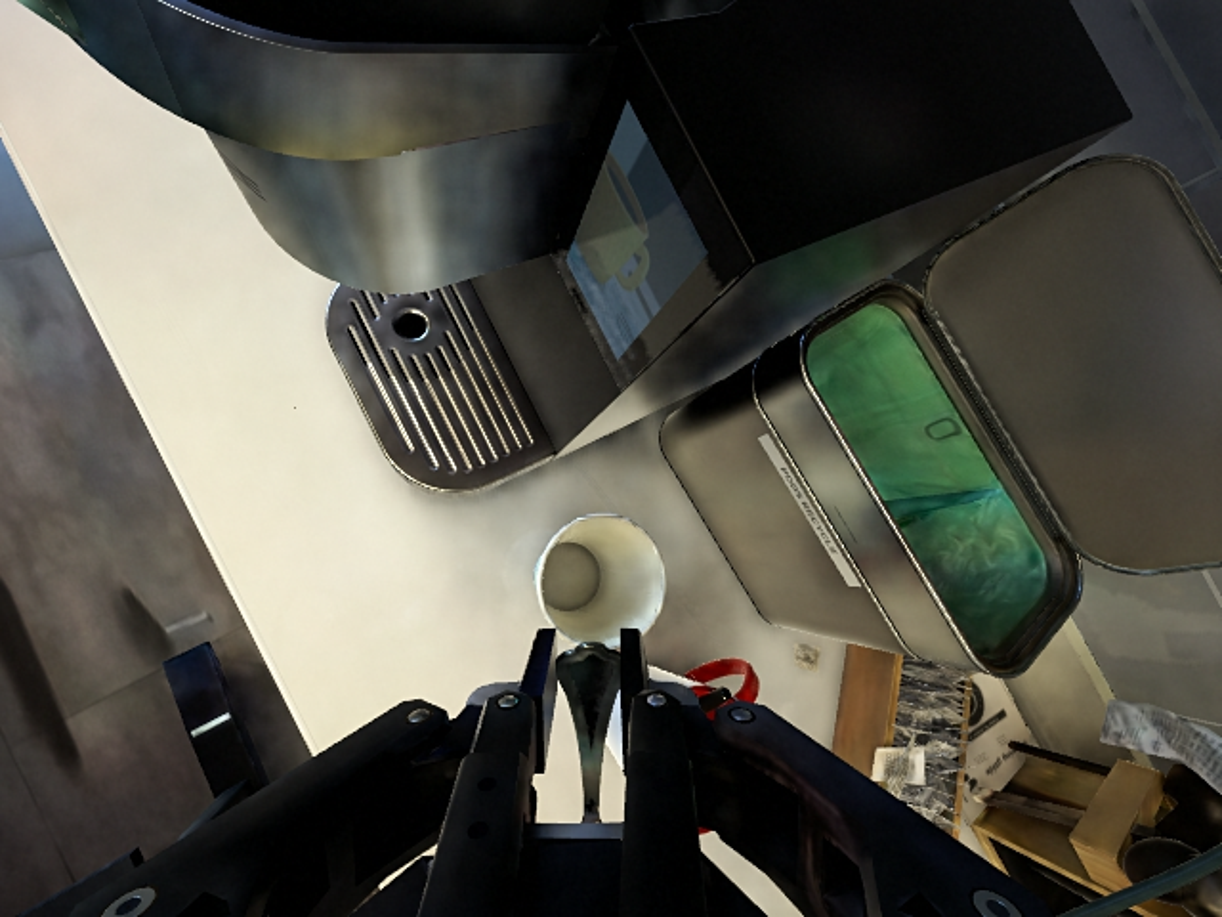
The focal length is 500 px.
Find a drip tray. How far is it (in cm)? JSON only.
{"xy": [401, 377], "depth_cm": 38.6}
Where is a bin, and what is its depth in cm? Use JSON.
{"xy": [1110, 314], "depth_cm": 27.1}
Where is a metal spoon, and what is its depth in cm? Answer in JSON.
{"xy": [587, 700], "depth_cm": 15.8}
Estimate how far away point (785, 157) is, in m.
0.155
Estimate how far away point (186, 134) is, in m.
0.411
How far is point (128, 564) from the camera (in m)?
1.034
